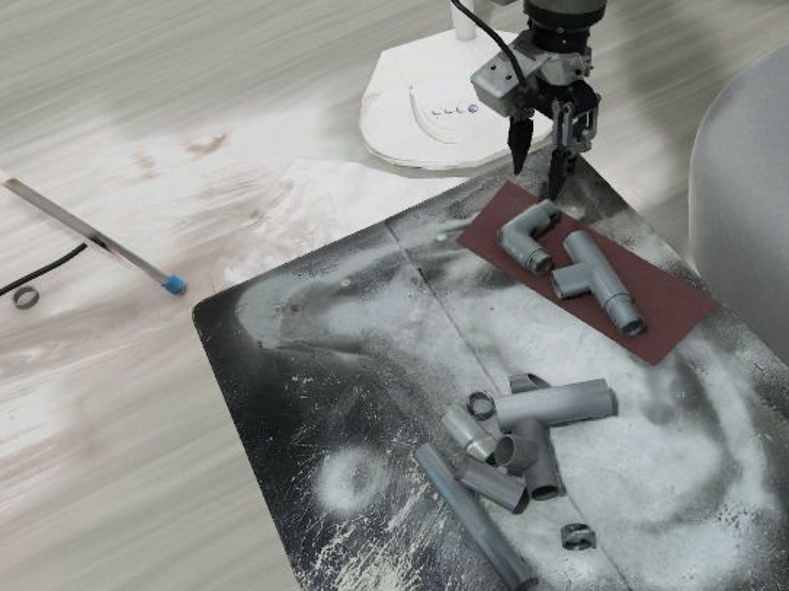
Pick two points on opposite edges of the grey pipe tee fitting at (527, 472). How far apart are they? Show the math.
Actual size ≈ 6.5 cm
Endpoints: (514, 424), (535, 500)
Apparent size = √((535 - 514)² + (500 - 424)²) = 79 px
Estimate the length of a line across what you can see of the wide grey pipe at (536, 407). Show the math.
Actual size ≈ 9.8 cm
Endpoints: (495, 415), (610, 395)
Apparent size = √((610 - 495)² + (415 - 395)²) = 117 px
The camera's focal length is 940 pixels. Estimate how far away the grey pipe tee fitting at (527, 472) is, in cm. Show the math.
Depth = focal length · actual size / apparent size = 940 · 6.5 / 79 = 77.3 cm
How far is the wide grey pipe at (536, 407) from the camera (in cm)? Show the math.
Depth = focal length · actual size / apparent size = 940 · 9.8 / 117 = 78.7 cm
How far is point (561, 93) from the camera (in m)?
0.823
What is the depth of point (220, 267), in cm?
137.6
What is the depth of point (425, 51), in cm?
160.2
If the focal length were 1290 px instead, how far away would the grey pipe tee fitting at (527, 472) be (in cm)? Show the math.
Depth = focal length · actual size / apparent size = 1290 · 6.5 / 79 = 106.1 cm
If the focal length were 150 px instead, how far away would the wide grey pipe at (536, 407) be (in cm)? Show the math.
Depth = focal length · actual size / apparent size = 150 · 9.8 / 117 = 12.6 cm
